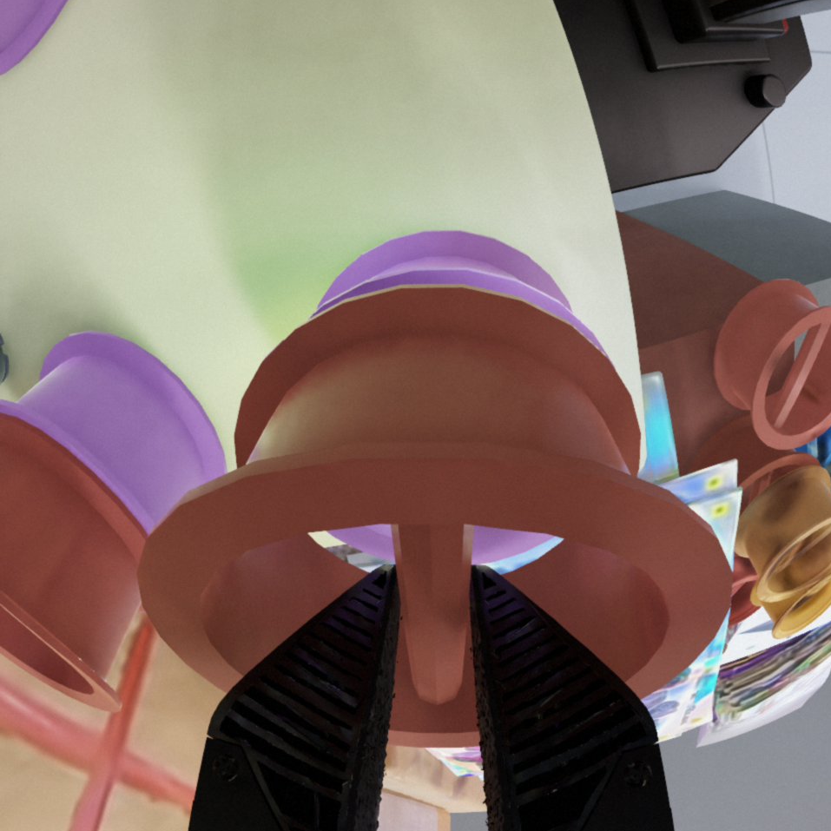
Please tell me the depth of the red plastic reel at pixel x=826, y=369 as seen from the camera.
Answer:
approx. 287 mm
How far is the tan plastic reel at pixel x=802, y=504 laterally from where the fingertips are?
Answer:
right 301 mm
What's the approach-axis offset to the tan plastic reel at pixel x=802, y=504 from the fingertips?
Answer:
approx. 129 mm
Left or right of the gripper: the red plastic reel at pixel x=826, y=369?
Answer:
right
